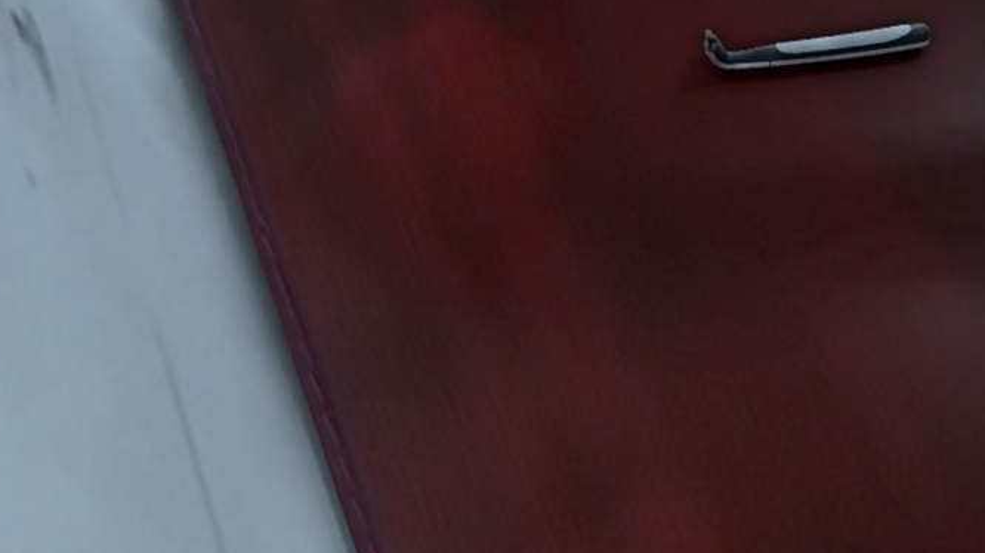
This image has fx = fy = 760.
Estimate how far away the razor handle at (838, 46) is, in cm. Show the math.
True size ≈ 11.7 cm
Edge pixels: (705, 50), (925, 44)
Size in the image = √((925 − 705)² + (50 − 44)²) = 220 px
Distance from the camera = focal length × true size ÷ size in the image = 760 × 11.7 ÷ 220 = 40.4 cm
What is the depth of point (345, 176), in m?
0.524
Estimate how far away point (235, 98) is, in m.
0.570
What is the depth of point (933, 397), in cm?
38.5
